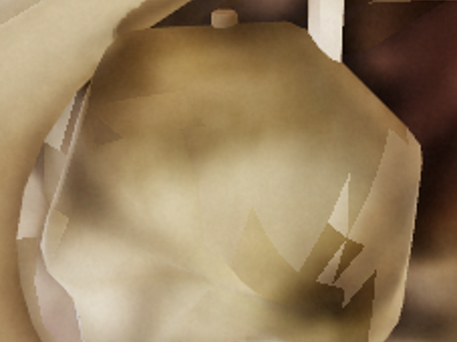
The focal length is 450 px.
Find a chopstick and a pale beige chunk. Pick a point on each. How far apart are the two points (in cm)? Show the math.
Chopstick: pixel (327, 33), depth ≈ 7.2 cm
Pale beige chunk: pixel (206, 240), depth ≈ 5.7 cm
Difference across the image ≈ 3.4 cm
Depth difference = 7.2 - 5.7 = 1.5 cm
Total distance = √(difference across the image² + depth difference²) = √(3.4² + 1.5²) = 3.7 cm
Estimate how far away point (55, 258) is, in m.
0.07
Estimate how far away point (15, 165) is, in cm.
8.9
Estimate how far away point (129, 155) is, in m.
0.06
